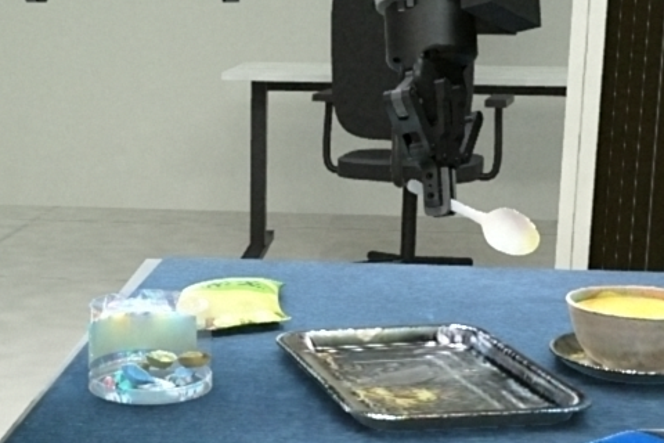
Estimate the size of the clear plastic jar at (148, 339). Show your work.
Physical size: about 9.7 cm
Endpoints: (88, 339), (211, 339)
Size in pixels = 211 - 88 = 123 px
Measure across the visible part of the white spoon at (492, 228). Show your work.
Physical size: about 2.7 cm
Endpoints: (488, 241), (499, 209)
Size in pixels = sqrt((499 - 488)^2 + (241 - 209)^2) = 34 px
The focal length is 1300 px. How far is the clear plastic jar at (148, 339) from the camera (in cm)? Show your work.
Distance from the camera = focal length * physical size / size in pixels = 1300 * 9.7 / 123 = 102.5 cm
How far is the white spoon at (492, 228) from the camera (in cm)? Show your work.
Distance from the camera = focal length * physical size / size in pixels = 1300 * 2.7 / 34 = 103.2 cm
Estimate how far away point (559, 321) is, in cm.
128.5
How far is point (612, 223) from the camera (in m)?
1.85
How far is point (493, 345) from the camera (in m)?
1.14
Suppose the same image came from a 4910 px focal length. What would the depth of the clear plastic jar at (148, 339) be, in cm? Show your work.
Distance from the camera = focal length * physical size / size in pixels = 4910 * 9.7 / 123 = 387.2 cm
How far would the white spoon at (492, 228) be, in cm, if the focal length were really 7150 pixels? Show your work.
Distance from the camera = focal length * physical size / size in pixels = 7150 * 2.7 / 34 = 567.8 cm
